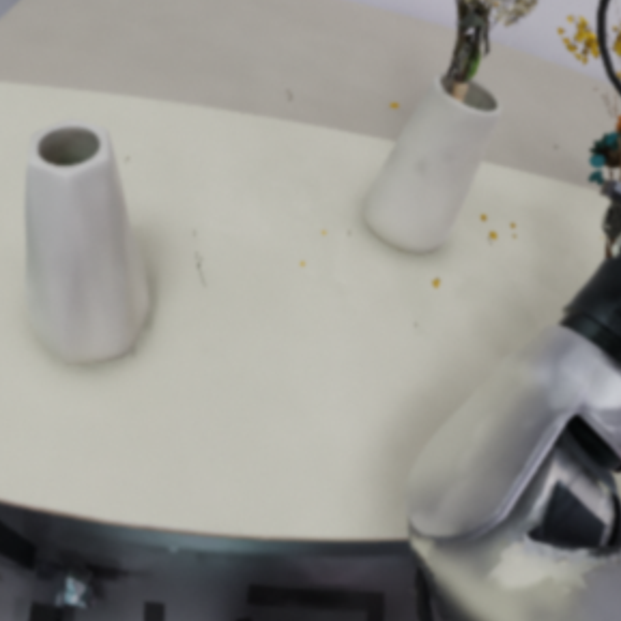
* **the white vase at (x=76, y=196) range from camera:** 216 millimetres
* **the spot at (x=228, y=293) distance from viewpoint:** 370 millimetres
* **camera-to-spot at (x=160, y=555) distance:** 931 millimetres
